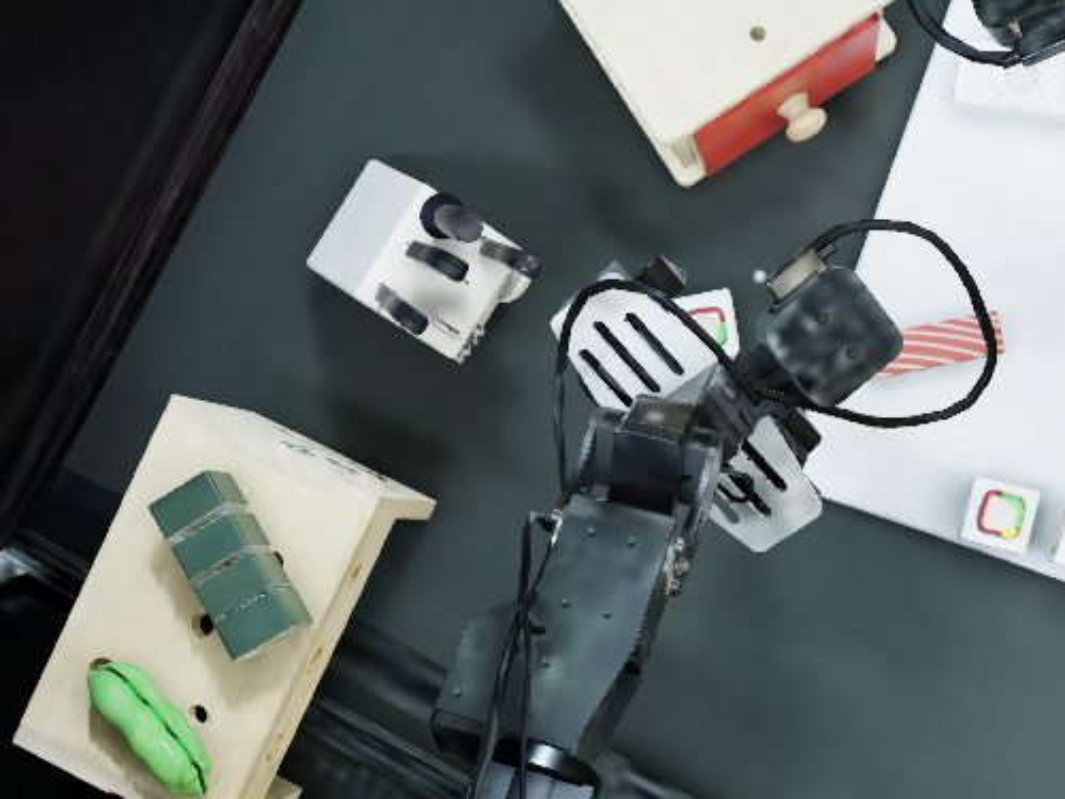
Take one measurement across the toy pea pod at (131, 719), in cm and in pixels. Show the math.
Actual span ≈ 8.6 cm
Edge pixels: (89, 671), (197, 796)
Apparent span = √((197 - 89)² + (796 - 671)²) = 165 px
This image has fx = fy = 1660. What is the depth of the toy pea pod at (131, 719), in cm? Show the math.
Distance = focal length · actual span / apparent span = 1660 · 8.6 / 165 = 86.5 cm
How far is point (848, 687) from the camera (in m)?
0.958
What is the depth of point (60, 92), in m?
0.867
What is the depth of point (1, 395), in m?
0.966
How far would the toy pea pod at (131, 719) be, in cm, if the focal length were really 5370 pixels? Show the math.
Distance = focal length · actual span / apparent span = 5370 · 8.6 / 165 = 279.9 cm
